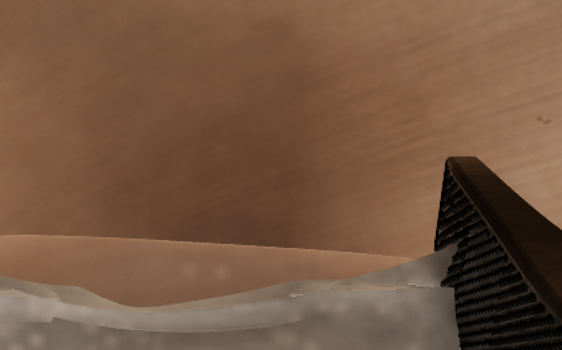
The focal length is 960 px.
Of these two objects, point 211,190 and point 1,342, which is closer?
point 1,342

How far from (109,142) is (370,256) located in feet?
0.277

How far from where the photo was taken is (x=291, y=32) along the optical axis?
0.210 m

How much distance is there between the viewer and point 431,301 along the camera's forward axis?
0.162 m

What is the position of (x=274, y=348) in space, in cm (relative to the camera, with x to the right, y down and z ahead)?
(-0.1, 3.1, 17.2)

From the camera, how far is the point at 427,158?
0.234 meters

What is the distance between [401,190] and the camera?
0.246m

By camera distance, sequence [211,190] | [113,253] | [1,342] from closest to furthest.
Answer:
[1,342] < [113,253] < [211,190]

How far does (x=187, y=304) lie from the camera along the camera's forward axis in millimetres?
171

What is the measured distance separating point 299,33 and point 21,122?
0.290 feet

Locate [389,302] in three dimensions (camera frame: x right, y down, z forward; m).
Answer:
(0.018, 0.021, 0.164)

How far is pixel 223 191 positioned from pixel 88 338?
96mm

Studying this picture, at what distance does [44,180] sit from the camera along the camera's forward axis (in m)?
0.275

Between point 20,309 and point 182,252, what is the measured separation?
0.147 ft

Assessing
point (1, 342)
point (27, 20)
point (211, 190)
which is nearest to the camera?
point (1, 342)

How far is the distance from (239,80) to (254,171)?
3.4cm

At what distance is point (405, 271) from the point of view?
16.5cm

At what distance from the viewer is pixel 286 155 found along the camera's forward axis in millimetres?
244

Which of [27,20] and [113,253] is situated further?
[27,20]

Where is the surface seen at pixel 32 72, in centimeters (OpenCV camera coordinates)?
(-6.2, -2.6, 23.8)

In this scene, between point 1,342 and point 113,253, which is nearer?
point 1,342

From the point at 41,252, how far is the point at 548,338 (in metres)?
0.109

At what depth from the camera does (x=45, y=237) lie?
205 mm
